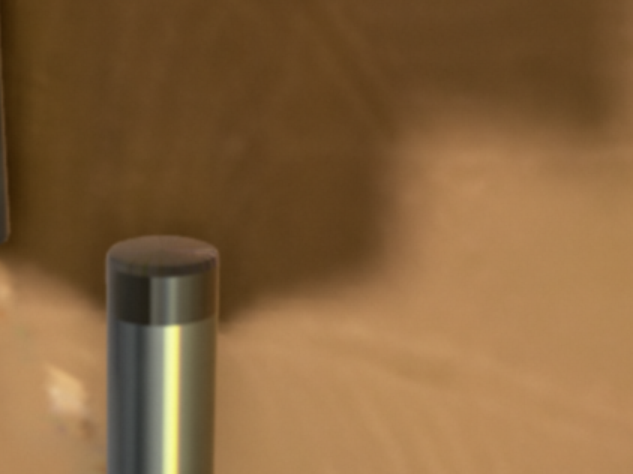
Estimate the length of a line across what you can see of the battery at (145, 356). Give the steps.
Physical size ≈ 1.0 cm
Edges: (106, 356), (217, 356)
Size in pixels = 217 - 106 = 111 px
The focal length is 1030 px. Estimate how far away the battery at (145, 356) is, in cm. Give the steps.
Depth = focal length * physical size / size in pixels = 1030 * 1.0 / 111 = 9.3 cm
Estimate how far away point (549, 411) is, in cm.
12.7
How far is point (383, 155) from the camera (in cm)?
12.3
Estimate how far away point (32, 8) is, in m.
0.12
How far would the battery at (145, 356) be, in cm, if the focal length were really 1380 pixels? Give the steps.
Depth = focal length * physical size / size in pixels = 1380 * 1.0 / 111 = 12.4 cm
